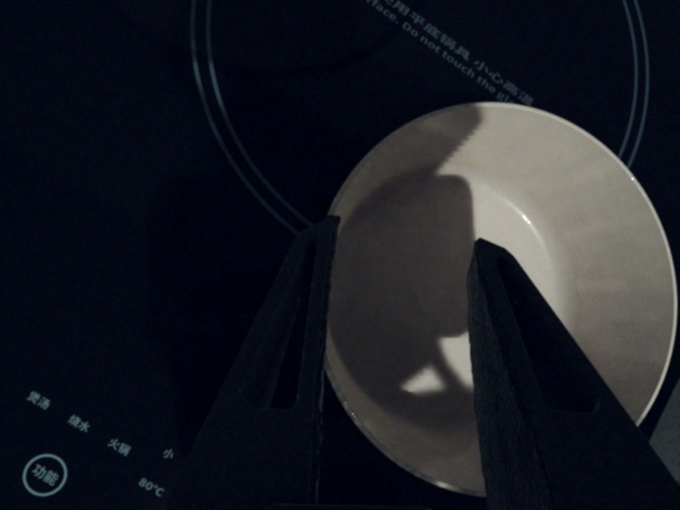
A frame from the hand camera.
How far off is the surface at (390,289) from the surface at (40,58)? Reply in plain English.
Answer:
Taking depth into account, the surface at (40,58) and the surface at (390,289) are 146 mm apart.
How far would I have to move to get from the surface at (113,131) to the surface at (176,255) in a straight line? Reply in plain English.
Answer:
As the crow flies, the surface at (113,131) to the surface at (176,255) is 48 mm.
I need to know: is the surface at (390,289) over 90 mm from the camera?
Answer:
yes
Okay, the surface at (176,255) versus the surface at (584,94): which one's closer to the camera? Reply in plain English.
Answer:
Checking the surface at (176,255) against the surface at (584,94), the one with less depth is the surface at (176,255).
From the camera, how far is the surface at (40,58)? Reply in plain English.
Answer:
From the viewpoint of this photo, the surface at (40,58) is 188 mm away.
